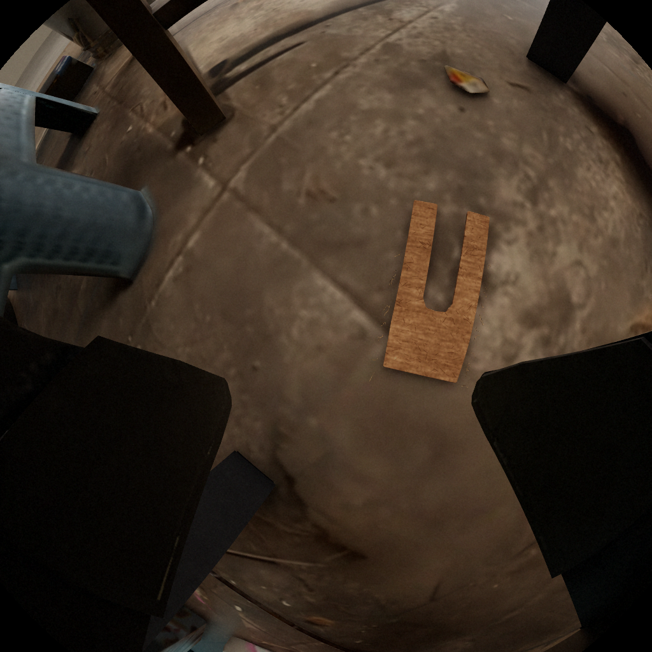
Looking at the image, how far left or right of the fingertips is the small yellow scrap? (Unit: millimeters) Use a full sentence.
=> Seen from the wrist camera, the small yellow scrap is offset from the fingertips by 98 mm right.
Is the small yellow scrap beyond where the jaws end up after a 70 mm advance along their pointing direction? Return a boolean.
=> True
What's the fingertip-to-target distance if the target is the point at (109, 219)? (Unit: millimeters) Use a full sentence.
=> Right now, the point at (109, 219) is 226 mm from the gripper tips.
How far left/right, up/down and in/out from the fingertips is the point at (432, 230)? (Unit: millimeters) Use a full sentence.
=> The three-part move needed to put the fingertips on the point at (432, 230) is 56 mm right, 25 mm up and 103 mm forward.
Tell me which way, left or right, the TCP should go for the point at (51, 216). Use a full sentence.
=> To grasp the point at (51, 216), the jaws have to slide left.
